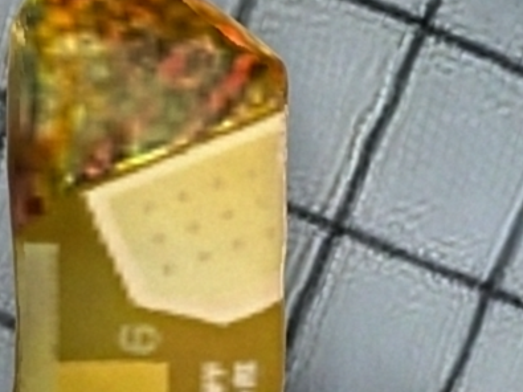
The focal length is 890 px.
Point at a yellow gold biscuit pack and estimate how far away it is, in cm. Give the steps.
Location: (143, 76)
Edge pixels: (13, 266), (284, 266)
Size in the image = 284 - 13 = 271 px
Actual size ≈ 4.4 cm
Depth = focal length × actual size / size in the image = 890 × 4.4 / 271 = 14.5 cm
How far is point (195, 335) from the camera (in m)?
0.147
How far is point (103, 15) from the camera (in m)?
0.137
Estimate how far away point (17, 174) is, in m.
0.140
